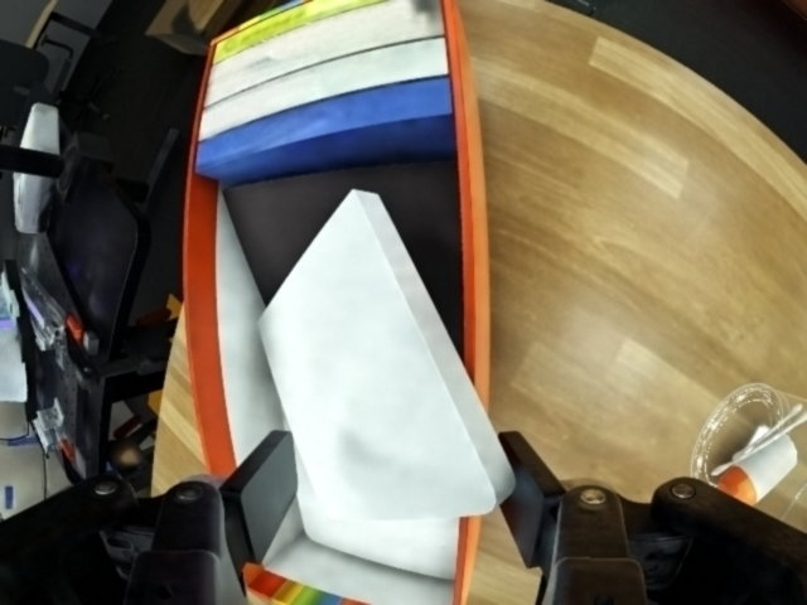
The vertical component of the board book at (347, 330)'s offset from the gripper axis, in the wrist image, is 38 millimetres up.
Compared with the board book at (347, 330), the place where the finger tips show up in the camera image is lower.
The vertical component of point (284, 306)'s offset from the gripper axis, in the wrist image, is 44 millimetres up.
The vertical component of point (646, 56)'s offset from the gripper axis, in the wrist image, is 195 millimetres up.
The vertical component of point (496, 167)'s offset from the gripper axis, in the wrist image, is 116 millimetres up.
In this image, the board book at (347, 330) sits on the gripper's left.
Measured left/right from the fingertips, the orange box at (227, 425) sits 74 millimetres to the left.
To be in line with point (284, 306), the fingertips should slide 45 millimetres to the left.
